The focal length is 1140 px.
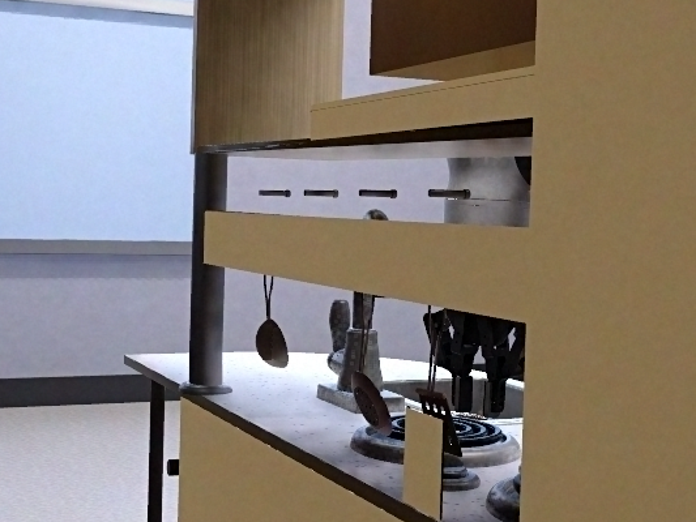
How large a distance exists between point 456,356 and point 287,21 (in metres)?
0.40

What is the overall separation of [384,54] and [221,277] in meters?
0.42

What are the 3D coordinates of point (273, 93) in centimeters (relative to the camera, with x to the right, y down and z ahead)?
(-7.9, -17.9, 121.4)

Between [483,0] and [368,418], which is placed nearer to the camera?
[483,0]

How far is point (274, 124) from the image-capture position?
3.991 ft

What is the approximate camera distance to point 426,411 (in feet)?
2.51

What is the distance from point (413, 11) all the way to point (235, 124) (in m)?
0.46

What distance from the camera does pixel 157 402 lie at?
140.0cm

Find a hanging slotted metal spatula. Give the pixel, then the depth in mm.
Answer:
(427, 397), 758 mm

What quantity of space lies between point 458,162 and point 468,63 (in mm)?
414

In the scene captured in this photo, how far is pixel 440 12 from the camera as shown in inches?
28.83

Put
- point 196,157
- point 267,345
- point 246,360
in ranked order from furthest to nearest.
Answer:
point 246,360 → point 196,157 → point 267,345

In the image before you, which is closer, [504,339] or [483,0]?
[483,0]

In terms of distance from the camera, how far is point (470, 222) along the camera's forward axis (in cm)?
114.5

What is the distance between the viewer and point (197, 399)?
1.16 m

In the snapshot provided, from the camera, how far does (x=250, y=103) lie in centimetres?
120.3

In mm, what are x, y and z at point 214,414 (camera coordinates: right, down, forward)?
(-130, 149, 1109)

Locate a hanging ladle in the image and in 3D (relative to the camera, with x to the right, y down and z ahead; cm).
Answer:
(270, 333), at (-6.9, 6.5, 101.9)

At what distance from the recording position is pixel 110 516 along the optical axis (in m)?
2.64
